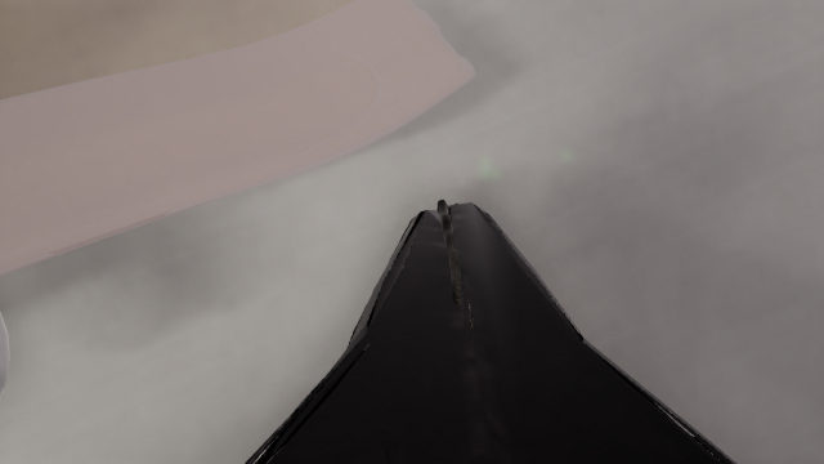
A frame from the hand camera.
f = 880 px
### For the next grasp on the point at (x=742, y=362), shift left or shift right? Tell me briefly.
Right.

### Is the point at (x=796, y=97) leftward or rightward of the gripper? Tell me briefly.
Right for the point at (x=796, y=97).

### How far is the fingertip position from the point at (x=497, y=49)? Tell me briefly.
Looks like 0.036 meters.

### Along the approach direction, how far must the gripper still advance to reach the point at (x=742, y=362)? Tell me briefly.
0.010 meters.

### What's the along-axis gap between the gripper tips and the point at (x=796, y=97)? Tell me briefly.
About 0.037 meters, forward only.

